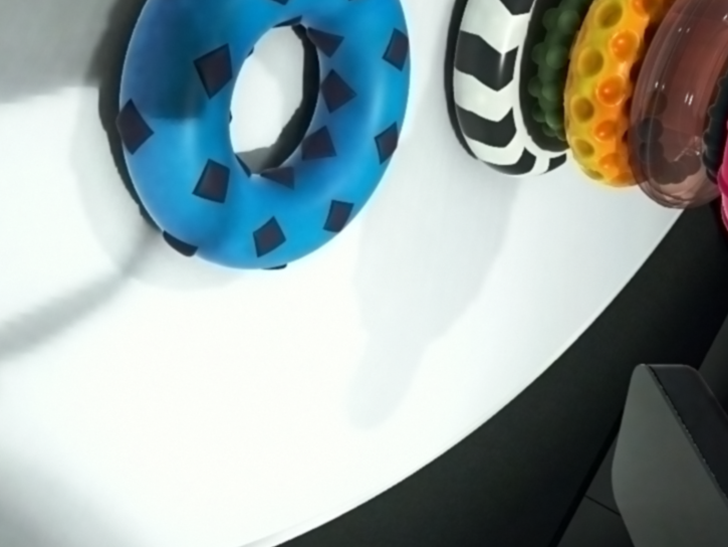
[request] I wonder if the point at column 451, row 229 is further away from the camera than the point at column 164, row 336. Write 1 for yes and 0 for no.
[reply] 1
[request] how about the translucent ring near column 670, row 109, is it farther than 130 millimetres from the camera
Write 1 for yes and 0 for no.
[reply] 1
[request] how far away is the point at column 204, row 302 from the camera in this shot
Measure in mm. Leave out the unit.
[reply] 262
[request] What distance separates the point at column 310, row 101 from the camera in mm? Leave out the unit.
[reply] 267
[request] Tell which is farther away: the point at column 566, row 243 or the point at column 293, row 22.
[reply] point at column 566, row 243
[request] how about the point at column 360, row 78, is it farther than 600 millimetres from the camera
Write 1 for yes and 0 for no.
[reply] 0
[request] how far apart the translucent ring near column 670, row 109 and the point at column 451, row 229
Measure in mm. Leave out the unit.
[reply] 107
